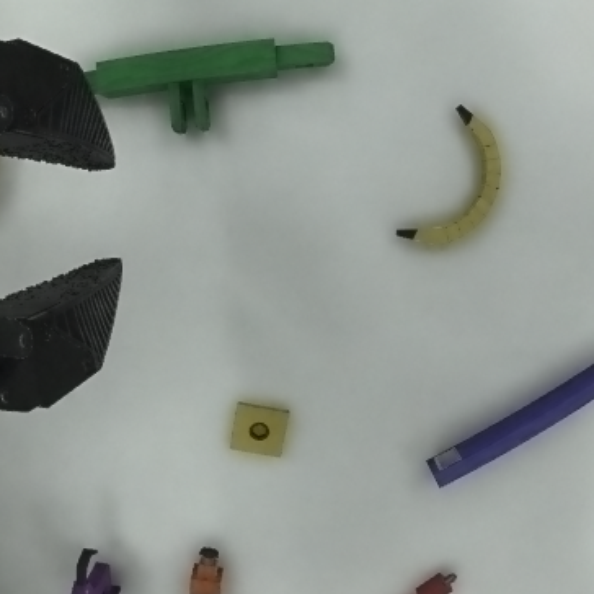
**Question:** Between the yellow curved toy at (x=495, y=178) and the point at (x=421, y=529), which sits closer to the tool tip?
**Answer:** The yellow curved toy at (x=495, y=178)

**Question:** I need to point straight at the purple toy animal at (x=92, y=586). How much left/right, how much up/down? In cm, please. A rough figure will do. Don't use digits.
**Answer:** Five centimetres left, then twenty-two centimetres down

**Question:** Sideways move to line up with the rod at (x=441, y=583), please. In cm, please. A rough figure will do. Don't use digits.
**Answer:** Sixteen centimetres right

